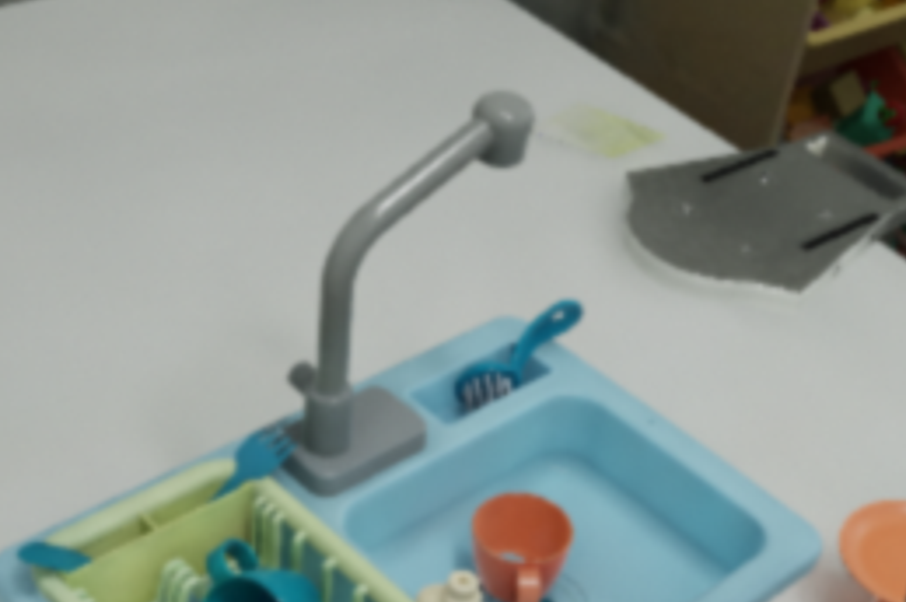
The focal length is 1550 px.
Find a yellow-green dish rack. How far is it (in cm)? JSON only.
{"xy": [134, 533], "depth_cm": 83.2}
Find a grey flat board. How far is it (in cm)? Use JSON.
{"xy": [785, 218], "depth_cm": 126.4}
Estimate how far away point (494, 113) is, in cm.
79.5
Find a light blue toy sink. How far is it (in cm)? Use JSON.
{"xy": [603, 449], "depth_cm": 96.4}
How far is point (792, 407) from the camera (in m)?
1.122
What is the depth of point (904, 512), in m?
0.966
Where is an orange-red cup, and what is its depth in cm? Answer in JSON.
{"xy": [522, 526], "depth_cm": 92.4}
